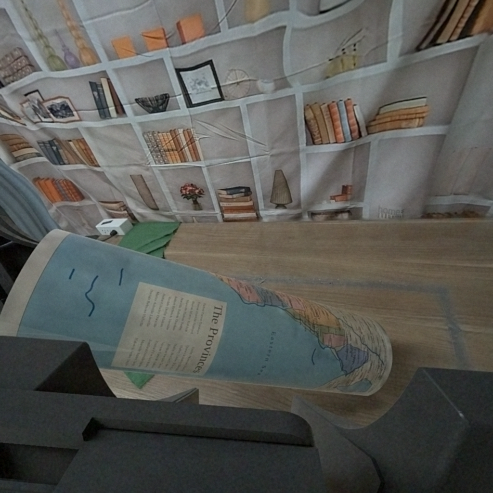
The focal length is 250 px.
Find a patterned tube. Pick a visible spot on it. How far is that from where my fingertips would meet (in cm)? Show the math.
Where the fingertips would meet: at (245, 398), depth ≈ 14.2 cm
Patterned tube: at (272, 341), depth ≈ 28.5 cm
Ahead = object depth − fingertip depth = 28.5 − 14.2 = 14.3 cm
Right of the fingertips ≈ 3.0 cm
Down from the fingertips ≈ 2.1 cm
Total distance = √(ahead² + right² + down²) = √(14.3² + 3.0² + 2.1²) = 14.8 cm
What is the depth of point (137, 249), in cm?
98.7
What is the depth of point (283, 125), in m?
0.696
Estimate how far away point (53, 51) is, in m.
0.703
